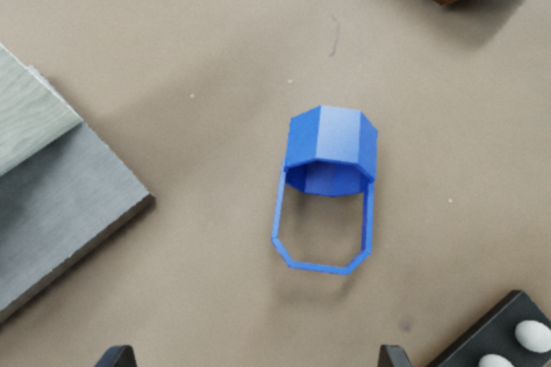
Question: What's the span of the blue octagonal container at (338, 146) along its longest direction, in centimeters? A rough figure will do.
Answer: approximately 10 centimeters

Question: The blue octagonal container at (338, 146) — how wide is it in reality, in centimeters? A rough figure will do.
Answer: approximately 7 centimeters

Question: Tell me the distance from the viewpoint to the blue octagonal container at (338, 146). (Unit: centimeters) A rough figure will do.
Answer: approximately 16 centimeters

